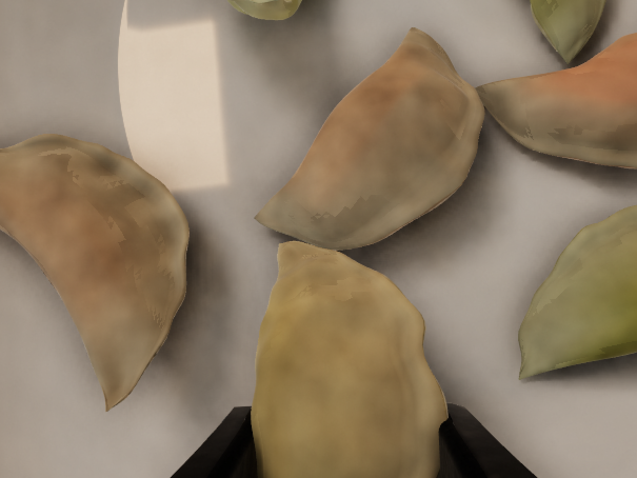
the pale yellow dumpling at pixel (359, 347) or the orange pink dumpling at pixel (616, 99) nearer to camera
I'd say the pale yellow dumpling.

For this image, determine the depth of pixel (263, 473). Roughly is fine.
I'd say 7 cm.

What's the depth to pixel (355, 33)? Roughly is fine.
That's 12 cm.

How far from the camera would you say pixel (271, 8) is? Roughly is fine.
It's roughly 10 cm from the lens.

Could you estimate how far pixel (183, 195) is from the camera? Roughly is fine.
The depth is 12 cm.

